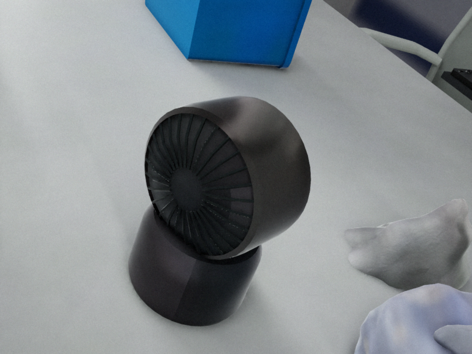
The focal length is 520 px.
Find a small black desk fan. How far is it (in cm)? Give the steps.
Position in the image: (182, 269)
Endpoints: (203, 326), (239, 95)
Span in pixels = sqrt((239 - 203)^2 + (326 - 95)^2) = 234 px
Physical span: about 14.3 cm
Distance = focal length * physical span / span in pixels = 520 * 14.3 / 234 = 31.8 cm
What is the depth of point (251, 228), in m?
0.269
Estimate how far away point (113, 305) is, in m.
0.318
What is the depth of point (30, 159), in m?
0.398
